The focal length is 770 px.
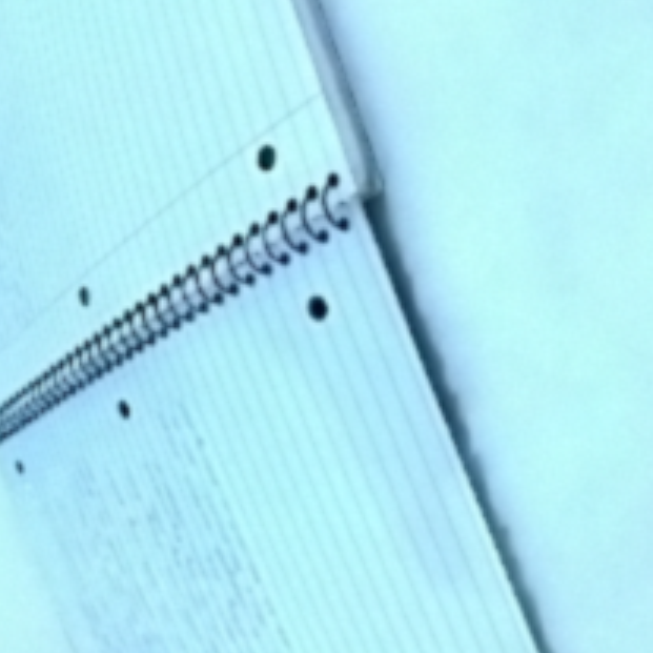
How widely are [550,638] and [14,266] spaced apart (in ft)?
0.849

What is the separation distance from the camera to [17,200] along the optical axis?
12.21 inches

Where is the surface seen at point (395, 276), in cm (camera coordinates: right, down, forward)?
(1.8, -1.3, 20.3)

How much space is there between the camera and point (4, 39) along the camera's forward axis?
0.308m

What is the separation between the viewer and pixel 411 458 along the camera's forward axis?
0.201 meters

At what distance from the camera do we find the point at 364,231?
19.9cm

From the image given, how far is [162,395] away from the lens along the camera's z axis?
265 millimetres

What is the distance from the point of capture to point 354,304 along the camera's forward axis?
204 mm

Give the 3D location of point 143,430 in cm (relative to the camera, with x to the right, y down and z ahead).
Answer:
(-6.8, 3.7, 27.7)

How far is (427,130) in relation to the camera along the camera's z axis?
7.52 inches

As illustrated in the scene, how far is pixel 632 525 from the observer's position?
0.169 m

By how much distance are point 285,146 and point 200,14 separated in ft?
0.189

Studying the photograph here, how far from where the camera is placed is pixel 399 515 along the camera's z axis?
0.679ft

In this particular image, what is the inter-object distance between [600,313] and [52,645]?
0.356 metres

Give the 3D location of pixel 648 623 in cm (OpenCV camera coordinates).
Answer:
(7.8, 7.3, 16.8)
